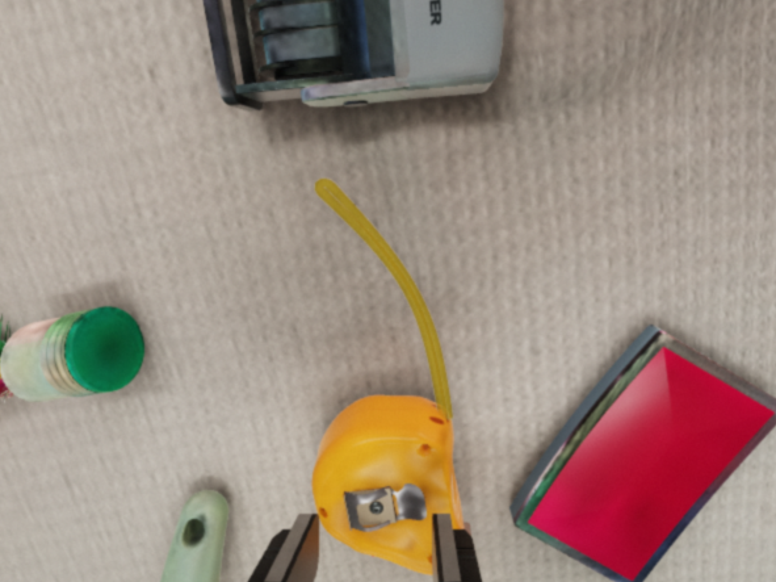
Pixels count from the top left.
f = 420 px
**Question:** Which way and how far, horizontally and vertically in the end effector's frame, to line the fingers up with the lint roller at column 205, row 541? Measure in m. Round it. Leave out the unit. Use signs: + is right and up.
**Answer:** [-0.09, -0.03]

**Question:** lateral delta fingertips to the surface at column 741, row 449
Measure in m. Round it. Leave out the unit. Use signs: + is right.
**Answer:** 0.17

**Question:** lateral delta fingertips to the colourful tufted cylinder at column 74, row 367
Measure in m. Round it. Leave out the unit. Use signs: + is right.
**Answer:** -0.12

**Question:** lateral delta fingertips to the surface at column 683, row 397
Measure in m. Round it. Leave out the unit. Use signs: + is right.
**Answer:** 0.14

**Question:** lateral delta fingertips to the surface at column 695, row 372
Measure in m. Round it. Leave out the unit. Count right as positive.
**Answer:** 0.14

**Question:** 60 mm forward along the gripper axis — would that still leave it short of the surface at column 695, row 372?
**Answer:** no

